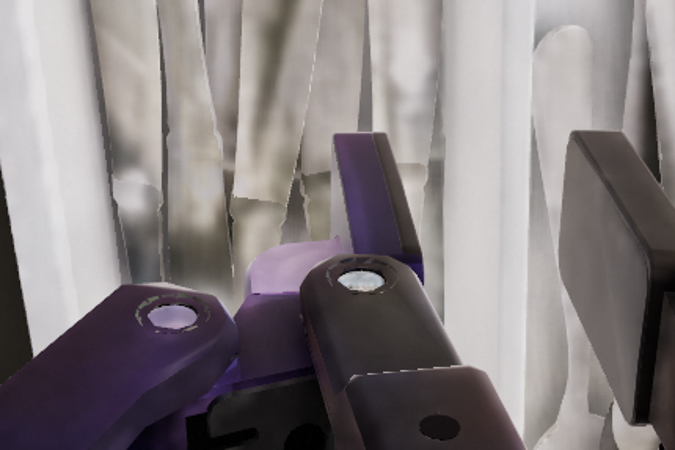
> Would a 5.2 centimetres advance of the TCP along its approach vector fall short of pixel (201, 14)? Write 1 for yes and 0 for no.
1
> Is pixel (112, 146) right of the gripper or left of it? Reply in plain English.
To line up with pixel (112, 146), the gripper must shift left.
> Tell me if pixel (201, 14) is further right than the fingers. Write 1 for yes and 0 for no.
0
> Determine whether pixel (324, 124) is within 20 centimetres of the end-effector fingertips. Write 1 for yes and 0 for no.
1
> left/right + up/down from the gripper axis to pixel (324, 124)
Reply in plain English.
The alignment correction needed for pixel (324, 124) in the gripper frame is 1.3 centimetres left and 3.3 centimetres down.
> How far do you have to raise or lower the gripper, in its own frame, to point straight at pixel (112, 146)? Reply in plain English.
In the end effector's frame, the vertical correction needed to align with pixel (112, 146) is 3.7 centimetres down.
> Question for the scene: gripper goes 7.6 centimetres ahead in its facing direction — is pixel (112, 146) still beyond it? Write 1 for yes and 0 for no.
1
